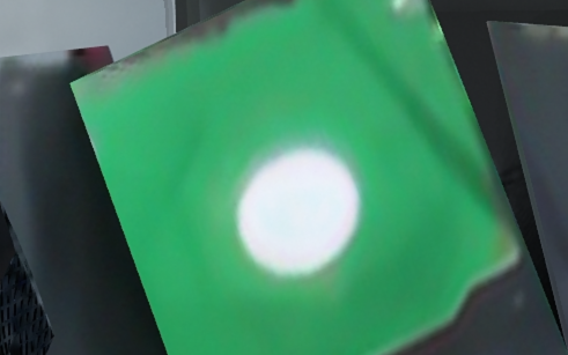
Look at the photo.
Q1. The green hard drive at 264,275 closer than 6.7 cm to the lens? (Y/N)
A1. N

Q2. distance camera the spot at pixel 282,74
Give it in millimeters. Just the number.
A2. 138

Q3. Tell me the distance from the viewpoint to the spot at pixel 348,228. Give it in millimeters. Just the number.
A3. 136

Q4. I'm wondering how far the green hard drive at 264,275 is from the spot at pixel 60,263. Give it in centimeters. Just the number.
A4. 3.9

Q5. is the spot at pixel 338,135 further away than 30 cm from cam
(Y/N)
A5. N

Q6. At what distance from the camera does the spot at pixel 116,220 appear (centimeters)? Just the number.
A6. 14.3

